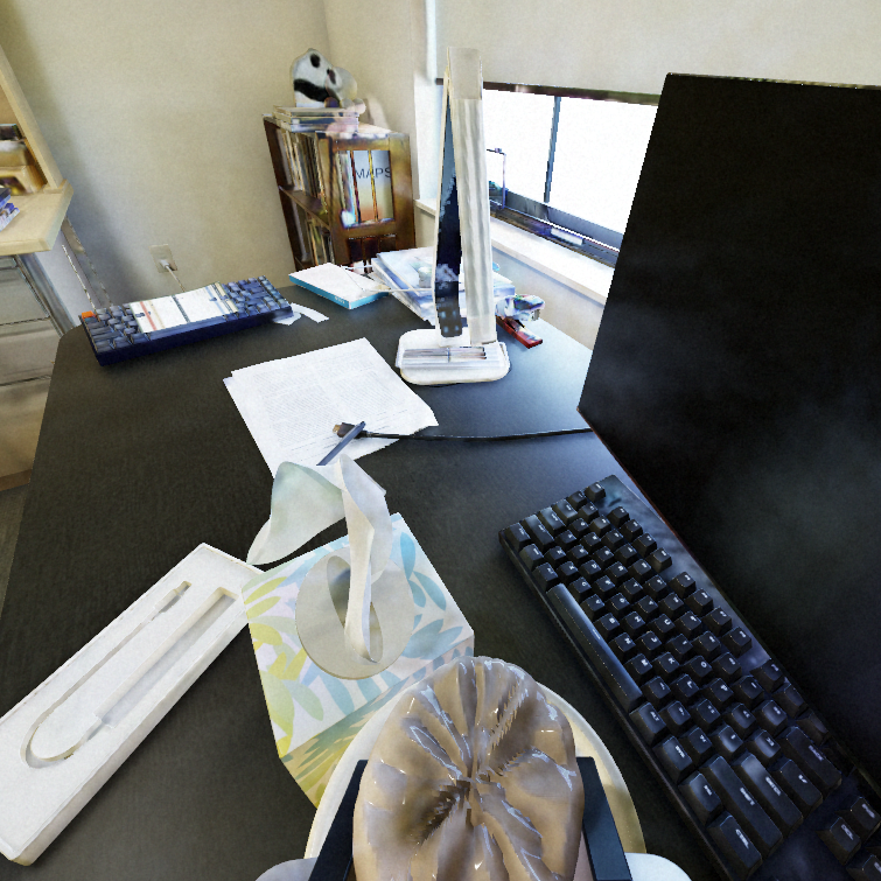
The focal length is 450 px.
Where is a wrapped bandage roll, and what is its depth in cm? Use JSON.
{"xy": [476, 734], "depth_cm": 9.9}
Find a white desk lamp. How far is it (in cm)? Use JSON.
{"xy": [460, 175], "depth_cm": 57.8}
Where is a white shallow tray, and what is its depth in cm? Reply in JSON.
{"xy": [144, 679], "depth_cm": 36.0}
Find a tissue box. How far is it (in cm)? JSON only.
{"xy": [341, 658], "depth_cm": 25.8}
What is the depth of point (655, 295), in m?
0.369
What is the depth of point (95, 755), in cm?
31.1
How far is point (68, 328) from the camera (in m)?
1.297
